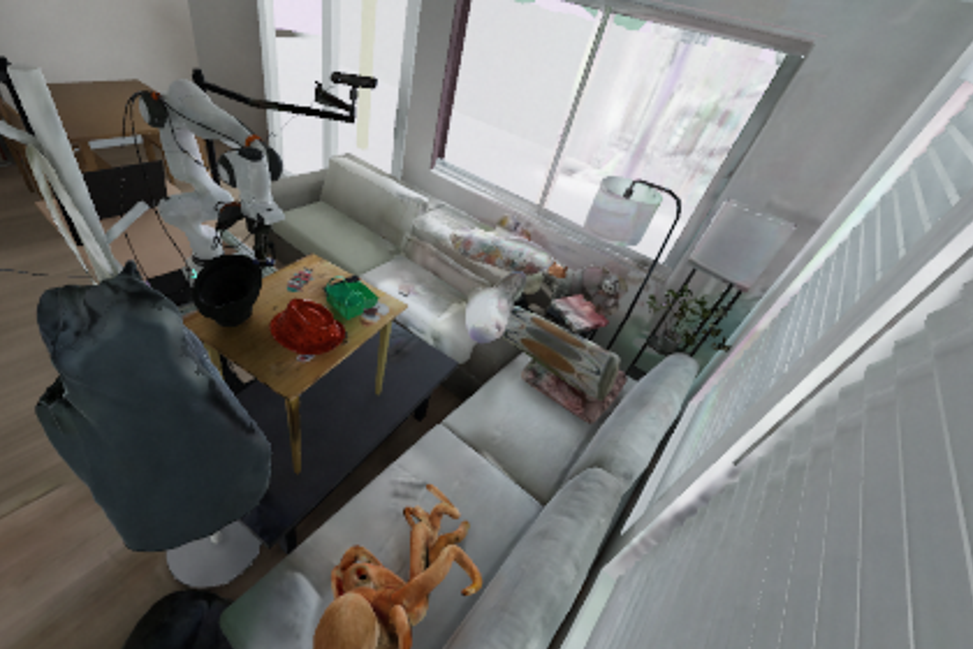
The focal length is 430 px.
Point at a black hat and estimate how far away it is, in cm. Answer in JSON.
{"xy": [228, 279], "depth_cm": 148.8}
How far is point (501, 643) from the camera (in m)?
1.023
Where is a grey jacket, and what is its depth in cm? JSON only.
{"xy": [144, 374], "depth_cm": 86.8}
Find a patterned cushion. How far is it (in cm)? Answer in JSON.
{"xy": [545, 348], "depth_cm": 205.0}
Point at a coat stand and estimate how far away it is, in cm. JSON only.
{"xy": [75, 186], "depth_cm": 72.7}
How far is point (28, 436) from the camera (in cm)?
201.3
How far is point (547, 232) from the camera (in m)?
2.754
